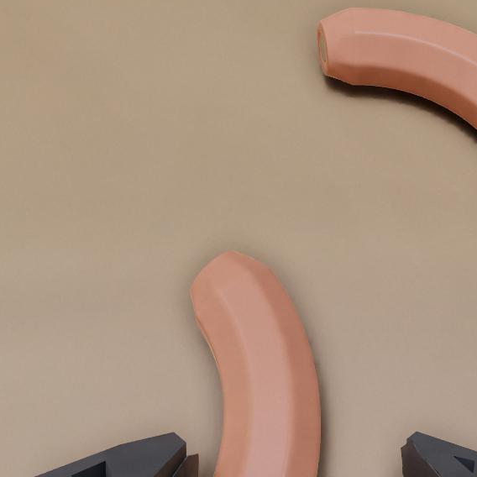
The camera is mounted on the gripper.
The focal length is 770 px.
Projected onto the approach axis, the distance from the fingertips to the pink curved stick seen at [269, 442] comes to 0.8 centimetres.
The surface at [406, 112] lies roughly 9.3 centimetres from the fingertips.
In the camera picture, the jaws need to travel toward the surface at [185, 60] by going up.
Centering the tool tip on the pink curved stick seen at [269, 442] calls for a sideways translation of 0.5 centimetres left.
